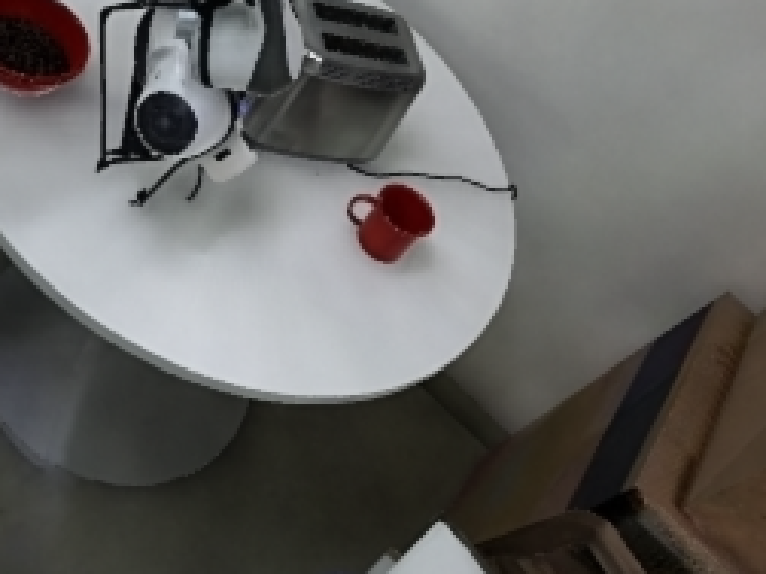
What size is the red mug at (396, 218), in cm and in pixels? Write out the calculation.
Physical span ≈ 11.7 cm
Endpoints: (355, 239), (428, 202)
Span in pixels = √((428 − 355)² + (239 − 202)²) = 82 px
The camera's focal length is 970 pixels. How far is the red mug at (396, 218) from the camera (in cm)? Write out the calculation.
Depth = focal length × physical span ÷ span in pixels = 970 × 11.7 ÷ 82 = 138.4 cm
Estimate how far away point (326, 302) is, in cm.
134.7
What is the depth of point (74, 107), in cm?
132.5
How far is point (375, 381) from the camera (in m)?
1.315
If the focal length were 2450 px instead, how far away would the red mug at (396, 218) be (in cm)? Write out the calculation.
Depth = focal length × physical span ÷ span in pixels = 2450 × 11.7 ÷ 82 = 349.6 cm
